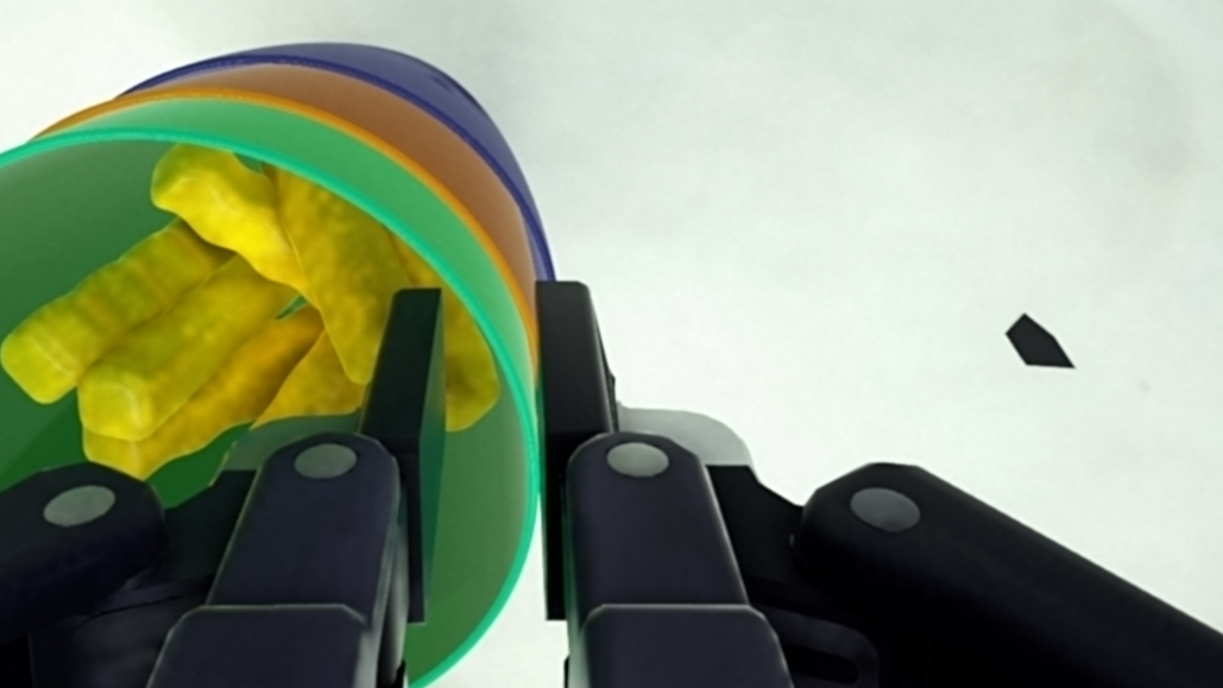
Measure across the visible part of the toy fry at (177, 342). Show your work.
Actual span ~ 1.2 cm
Endpoints: (155, 319), (209, 377)
Span in pixels = sqrt((209 - 155)**2 + (377 - 319)**2) = 79 px
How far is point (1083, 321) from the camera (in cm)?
23.4
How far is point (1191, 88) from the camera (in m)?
0.22
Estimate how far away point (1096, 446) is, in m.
0.24
